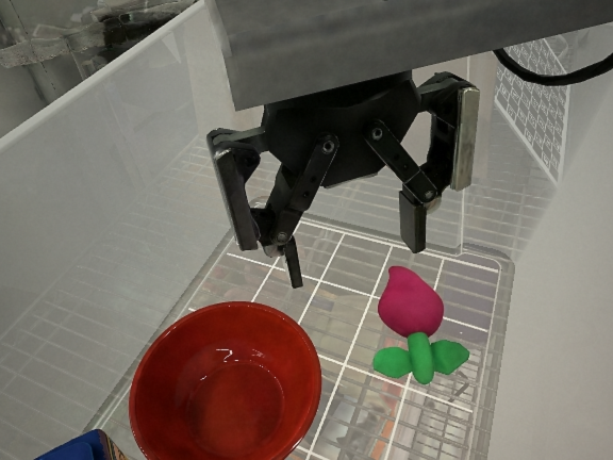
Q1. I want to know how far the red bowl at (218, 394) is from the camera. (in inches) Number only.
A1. 16.6

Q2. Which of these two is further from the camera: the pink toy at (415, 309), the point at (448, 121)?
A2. pink toy at (415, 309)

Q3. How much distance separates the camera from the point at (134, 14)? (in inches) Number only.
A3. 34.7

